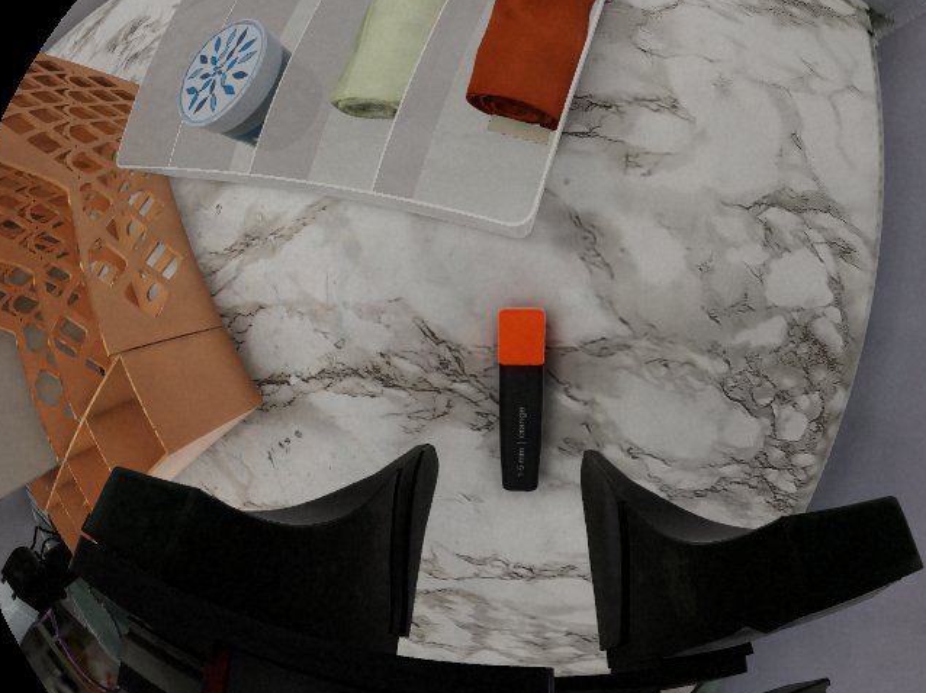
**Question:** Are the jaws nearer the black highlighter at (521, 467) or the rust red rolled cloth at (517, 87)?
**Answer:** The black highlighter

**Question:** Is the orange desk organizer at (176, 412) positioned less than 38 cm from the arm's fingertips? (yes/no)
**Answer:** Yes

**Question:** Is the spot at (629, 334) left or right of the robot hand?
**Answer:** Right

**Question:** I need to know which of the spot at (920, 150) and the spot at (370, 370) is closer to the gripper fingertips.
**Answer:** The spot at (370, 370)

**Question:** how far forward along the approach axis is the spot at (629, 334) relative to the finger tips
**Answer:** 8.6 cm

